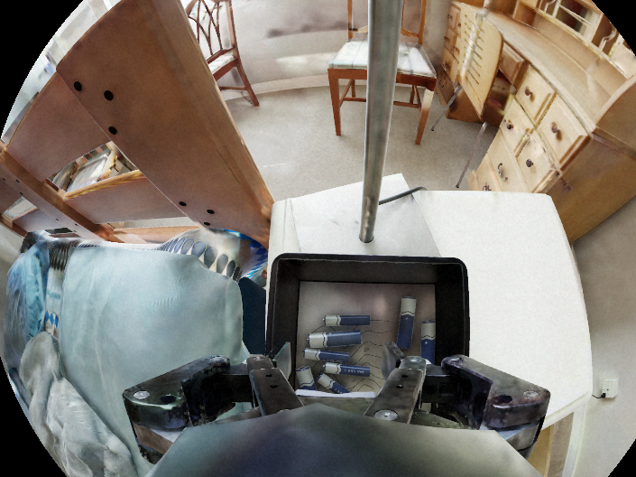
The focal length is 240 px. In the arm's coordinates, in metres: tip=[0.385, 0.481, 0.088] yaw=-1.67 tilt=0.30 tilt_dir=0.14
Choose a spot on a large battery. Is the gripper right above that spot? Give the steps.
Large battery: pixel (312, 338)
Spot straight below the gripper: (342, 352)
Error right in the picture: about -0.027 m
Error up in the picture: about 0.012 m
Picture right, in the arm's axes = (cos(yaw), sin(yaw)) = (cos(-1.67), sin(-1.67)) = (-0.099, -0.995)
Picture up, in the arm's axes = (-sin(yaw), cos(yaw)) = (0.995, -0.099)
Move = error right * picture right + error up * picture up = -0.027 * (-0.099, -0.995) + 0.012 * (0.995, -0.099) = (0.015, 0.026) m
New position = tip + move = (0.385, 0.481) + (0.015, 0.026) = (0.400, 0.507) m
Distance to move = sqrt(0.015^2 + 0.026^2) = 0.030 m
Lined up (within 0.02 m)? 0.030 >= 0.02, so no
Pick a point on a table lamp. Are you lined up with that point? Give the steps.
Table lamp: pixel (409, 233)
Spot straight below the gripper: (342, 352)
Error right in the picture: about 0.075 m
Error up in the picture: about 0.125 m
Picture right, in the arm's axes = (cos(yaw), sin(yaw)) = (cos(-1.67), sin(-1.67)) = (-0.099, -0.995)
Picture up, in the arm's axes = (-sin(yaw), cos(yaw)) = (0.995, -0.099)
Move = error right * picture right + error up * picture up = 0.075 * (-0.099, -0.995) + 0.125 * (0.995, -0.099) = (0.117, -0.087) m
New position = tip + move = (0.385, 0.481) + (0.117, -0.087) = (0.502, 0.394) m
Distance to move = sqrt(0.117^2 + (-0.087)^2) = 0.146 m
Lined up (within 0.02 m)? 0.146 >= 0.02, so no
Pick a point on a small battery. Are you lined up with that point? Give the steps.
Small battery: pixel (348, 369)
Spot straight below the gripper: (342, 352)
Error right in the picture: about 0.006 m
Error up in the picture: about -0.017 m
Picture right, in the arm's axes = (cos(yaw), sin(yaw)) = (cos(-1.67), sin(-1.67)) = (-0.099, -0.995)
Picture up, in the arm's axes = (-sin(yaw), cos(yaw)) = (0.995, -0.099)
Move = error right * picture right + error up * picture up = 0.006 * (-0.099, -0.995) + (-0.017) * (0.995, -0.099) = (-0.018, -0.004) m
New position = tip + move = (0.385, 0.481) + (-0.018, -0.004) = (0.367, 0.477) m
Distance to move = sqrt((-0.018)^2 + (-0.004)^2) = 0.018 m
Lined up (within 0.02 m)? 0.018 < 0.02, so yes
